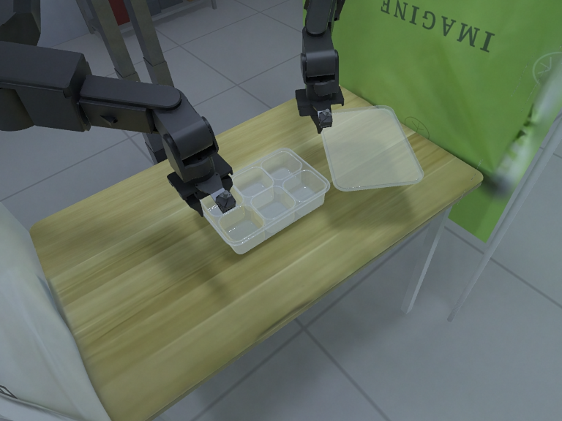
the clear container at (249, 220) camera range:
0.937 meters
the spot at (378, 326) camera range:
1.515 meters
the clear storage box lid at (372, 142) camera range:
0.908 meters
